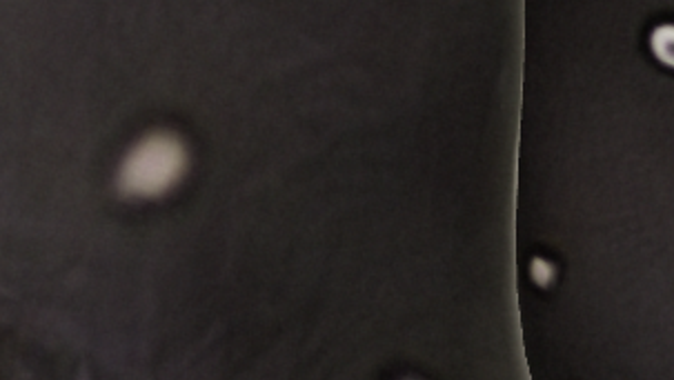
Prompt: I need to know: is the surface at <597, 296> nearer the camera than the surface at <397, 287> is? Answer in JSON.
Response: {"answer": false}

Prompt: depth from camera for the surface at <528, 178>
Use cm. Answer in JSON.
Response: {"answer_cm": 13.8}

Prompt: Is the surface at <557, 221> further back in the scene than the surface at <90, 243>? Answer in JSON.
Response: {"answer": true}

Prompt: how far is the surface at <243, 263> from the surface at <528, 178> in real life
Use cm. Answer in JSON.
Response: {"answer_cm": 8.4}

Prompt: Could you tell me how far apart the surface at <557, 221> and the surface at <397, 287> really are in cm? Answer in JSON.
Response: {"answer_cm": 7.5}

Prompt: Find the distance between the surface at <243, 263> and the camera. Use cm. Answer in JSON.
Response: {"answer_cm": 6.1}

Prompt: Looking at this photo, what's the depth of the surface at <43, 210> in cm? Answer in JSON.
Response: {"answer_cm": 6.3}

